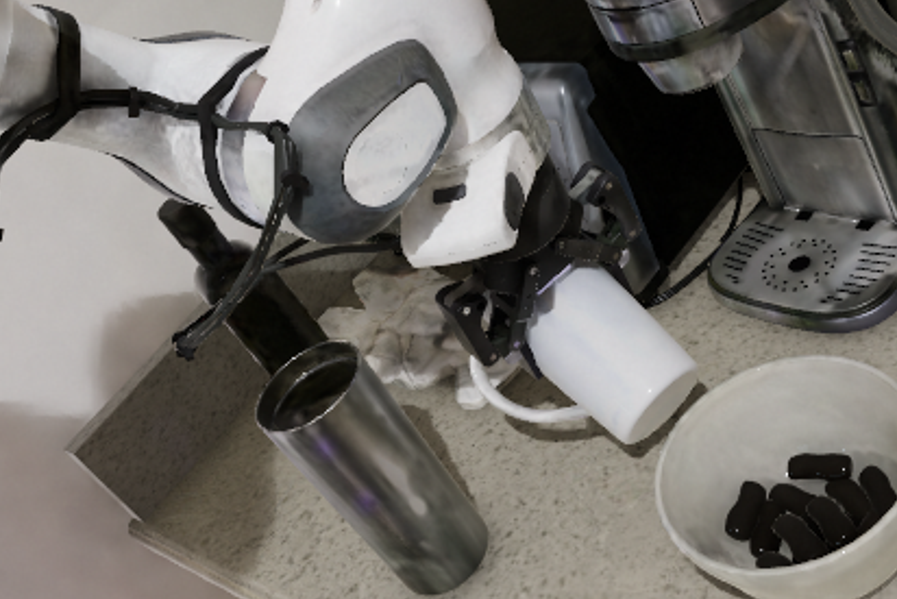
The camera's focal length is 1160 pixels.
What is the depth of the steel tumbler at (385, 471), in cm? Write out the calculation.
Physical size ≈ 19.7 cm
Endpoints: (286, 363), (476, 570)
Apparent size = √((476 - 286)² + (570 - 363)²) = 281 px
Depth = focal length · physical size / apparent size = 1160 · 19.7 / 281 = 81.3 cm
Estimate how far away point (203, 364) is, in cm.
109.5
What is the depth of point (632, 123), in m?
0.893
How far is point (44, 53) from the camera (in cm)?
55.7
